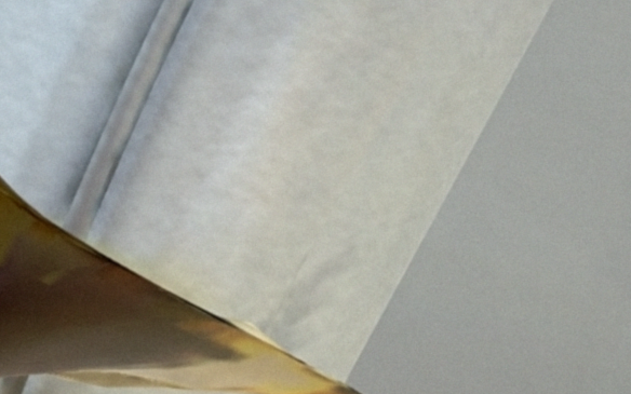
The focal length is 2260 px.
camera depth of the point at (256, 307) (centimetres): 43.9
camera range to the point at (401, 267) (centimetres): 47.6
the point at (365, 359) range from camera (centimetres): 73.7
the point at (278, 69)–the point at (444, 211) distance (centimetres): 31.4
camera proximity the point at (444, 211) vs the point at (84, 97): point at (84, 97)
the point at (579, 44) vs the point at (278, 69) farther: point at (579, 44)
